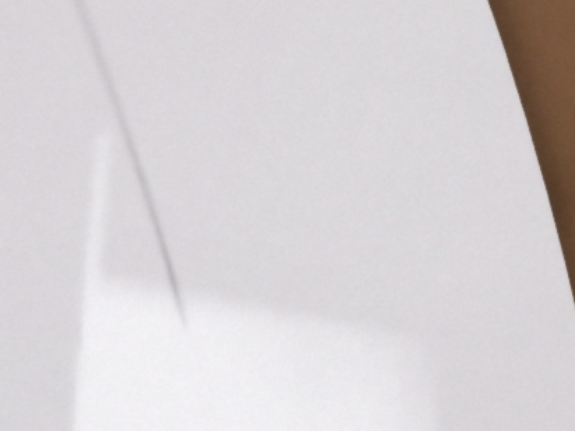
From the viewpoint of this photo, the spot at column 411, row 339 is 11.9 cm away.
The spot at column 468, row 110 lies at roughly 11.8 cm from the camera.
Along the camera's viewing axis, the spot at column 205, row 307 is 12.1 cm out.
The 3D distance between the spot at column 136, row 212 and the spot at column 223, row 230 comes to 0.9 cm.
